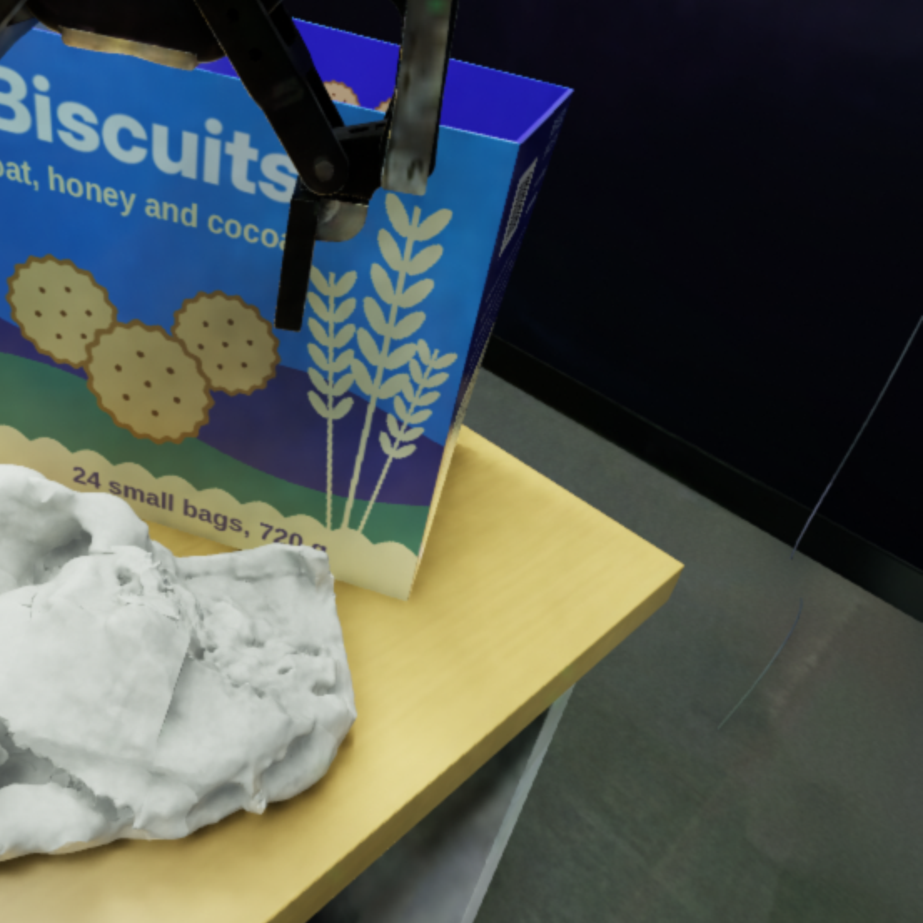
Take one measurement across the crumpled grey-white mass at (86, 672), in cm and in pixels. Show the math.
True size ≈ 13.5 cm
Opposite edges: (56, 482), (113, 840)
Size in pixels = sqrt((113 - 56)^2 + (840 - 482)^2) = 363 px
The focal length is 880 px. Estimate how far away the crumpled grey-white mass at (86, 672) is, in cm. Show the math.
Depth = focal length * true size / size in pixels = 880 * 13.5 / 363 = 32.7 cm
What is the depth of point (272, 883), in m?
0.314
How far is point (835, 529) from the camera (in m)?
1.837
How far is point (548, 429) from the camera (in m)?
2.152
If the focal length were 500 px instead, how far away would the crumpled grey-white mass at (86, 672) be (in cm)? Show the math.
Depth = focal length * true size / size in pixels = 500 * 13.5 / 363 = 18.6 cm
